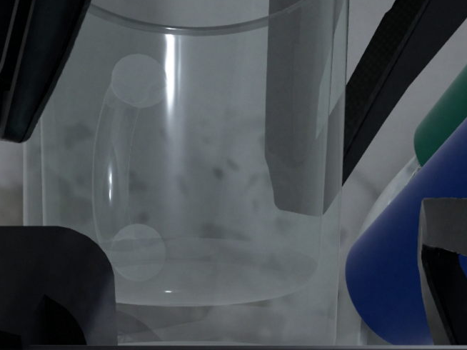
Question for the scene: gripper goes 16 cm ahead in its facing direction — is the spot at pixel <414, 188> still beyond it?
Nope
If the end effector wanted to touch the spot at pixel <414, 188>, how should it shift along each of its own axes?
7.5 cm to the right; 3.3 cm down; 12.3 cm forward
